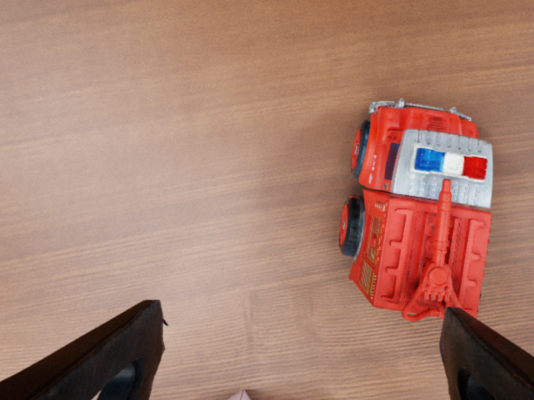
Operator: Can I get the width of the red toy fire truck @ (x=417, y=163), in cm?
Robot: Something like 6.9 cm.
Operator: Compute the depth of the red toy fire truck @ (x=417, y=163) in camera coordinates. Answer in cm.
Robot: Maybe 13.5 cm.
